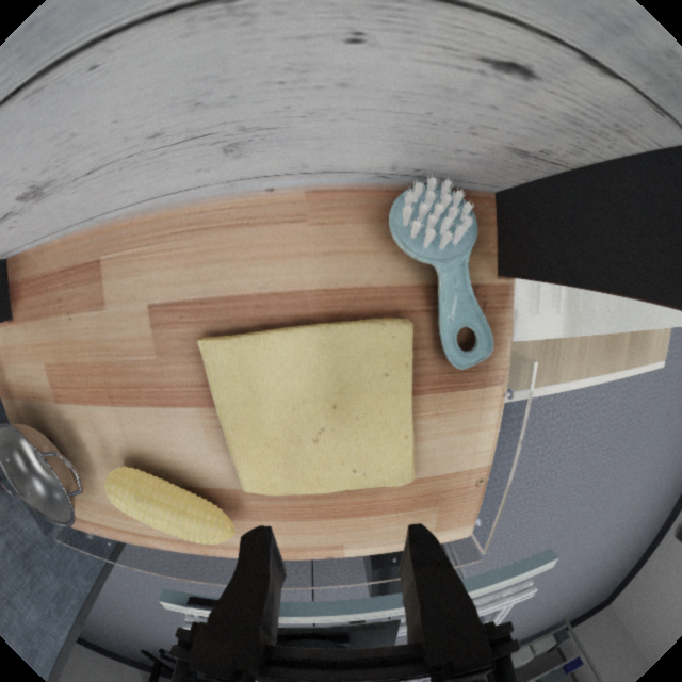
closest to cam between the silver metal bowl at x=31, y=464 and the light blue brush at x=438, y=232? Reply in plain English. Comparing the silver metal bowl at x=31, y=464 with the light blue brush at x=438, y=232, the nearer to the camera is the light blue brush.
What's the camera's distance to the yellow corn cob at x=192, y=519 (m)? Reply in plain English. From the viewpoint of this photo, the yellow corn cob at x=192, y=519 is 0.150 m away.
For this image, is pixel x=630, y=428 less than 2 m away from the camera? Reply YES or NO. YES
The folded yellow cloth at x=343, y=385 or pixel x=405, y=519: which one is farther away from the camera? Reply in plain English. Seen from the camera, of the folded yellow cloth at x=343, y=385 and pixel x=405, y=519 the further one is pixel x=405, y=519.
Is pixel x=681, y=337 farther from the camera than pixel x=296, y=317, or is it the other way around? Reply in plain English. Looking at pixel x=681, y=337 and pixel x=296, y=317, the one further back is pixel x=681, y=337.
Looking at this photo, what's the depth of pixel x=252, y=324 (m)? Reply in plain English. The camera is separated from pixel x=252, y=324 by 0.151 m.
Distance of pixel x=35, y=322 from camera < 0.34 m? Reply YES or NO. YES
